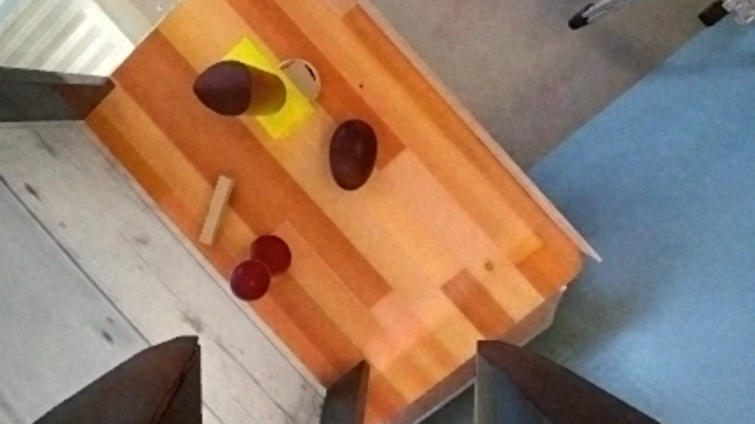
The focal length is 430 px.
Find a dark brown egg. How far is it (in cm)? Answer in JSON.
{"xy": [356, 143], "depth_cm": 32.7}
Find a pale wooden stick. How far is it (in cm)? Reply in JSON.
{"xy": [206, 232], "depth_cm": 37.6}
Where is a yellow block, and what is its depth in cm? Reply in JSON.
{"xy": [302, 109], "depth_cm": 26.6}
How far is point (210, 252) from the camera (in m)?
0.390
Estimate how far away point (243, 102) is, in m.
0.200
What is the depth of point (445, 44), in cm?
86.8
